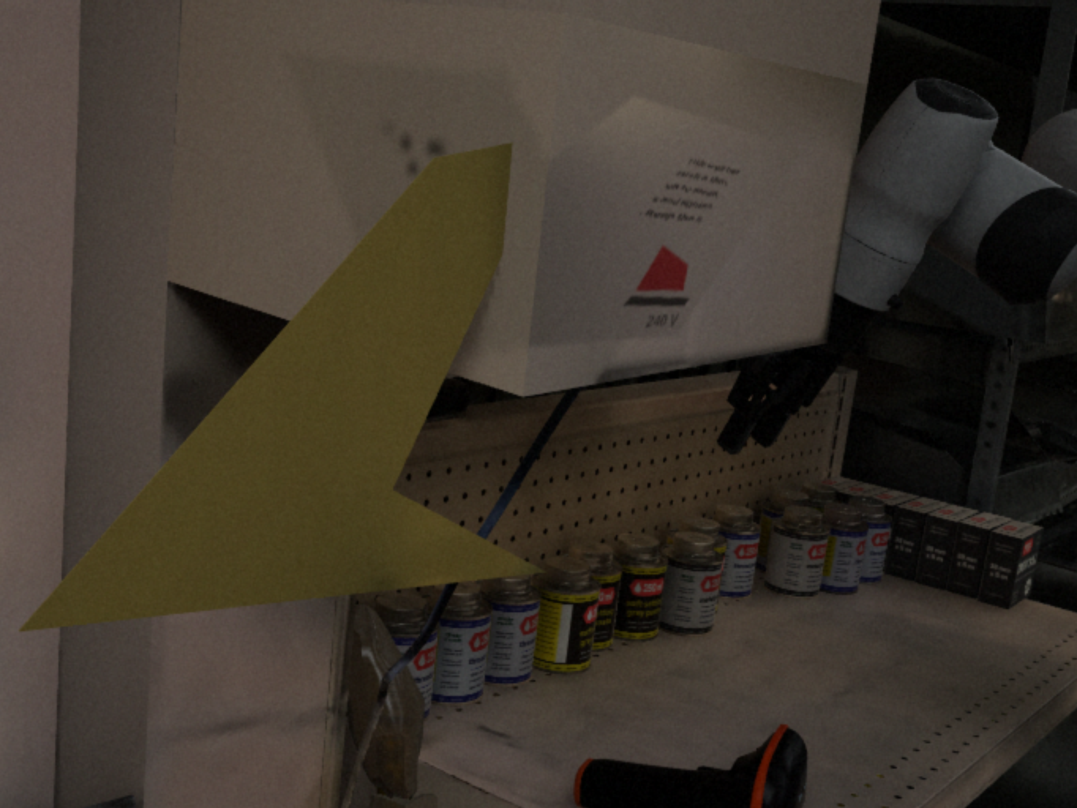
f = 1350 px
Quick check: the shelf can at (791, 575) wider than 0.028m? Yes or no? Yes.
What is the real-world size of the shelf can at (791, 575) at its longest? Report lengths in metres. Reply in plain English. Judging from the image, the shelf can at (791, 575) is about 0.11m long.
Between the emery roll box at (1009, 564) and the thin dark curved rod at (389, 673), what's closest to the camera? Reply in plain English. Comparing the emery roll box at (1009, 564) and the thin dark curved rod at (389, 673), the smaller distance from the camera belongs to the thin dark curved rod.
